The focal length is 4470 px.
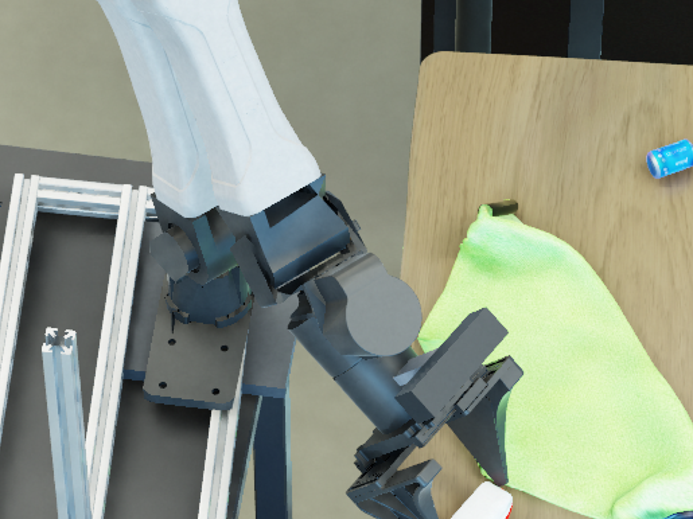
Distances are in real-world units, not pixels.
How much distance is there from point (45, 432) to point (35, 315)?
0.357 feet

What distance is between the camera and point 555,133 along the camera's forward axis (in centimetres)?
350.3

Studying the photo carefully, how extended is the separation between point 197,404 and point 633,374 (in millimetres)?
330

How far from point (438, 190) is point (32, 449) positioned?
388 millimetres

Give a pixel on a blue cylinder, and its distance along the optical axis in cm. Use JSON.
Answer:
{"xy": [665, 160], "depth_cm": 346.1}

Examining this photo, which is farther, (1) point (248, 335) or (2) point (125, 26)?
(1) point (248, 335)

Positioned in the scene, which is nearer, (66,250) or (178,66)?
(178,66)

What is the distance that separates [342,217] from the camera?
3179mm

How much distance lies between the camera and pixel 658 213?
136.09 inches

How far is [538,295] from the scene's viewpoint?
340.8 cm

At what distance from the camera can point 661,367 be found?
132.66 inches

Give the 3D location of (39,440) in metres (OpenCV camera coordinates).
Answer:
(-0.230, 0.135, 3.339)

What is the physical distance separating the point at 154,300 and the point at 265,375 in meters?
0.111

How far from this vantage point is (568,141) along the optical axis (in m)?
3.499

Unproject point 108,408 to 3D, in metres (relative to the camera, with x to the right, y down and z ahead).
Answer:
(-0.178, 0.111, 3.329)

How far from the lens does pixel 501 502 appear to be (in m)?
3.261

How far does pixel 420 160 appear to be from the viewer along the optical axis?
348.8cm

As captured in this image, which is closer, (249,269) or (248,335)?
(249,269)
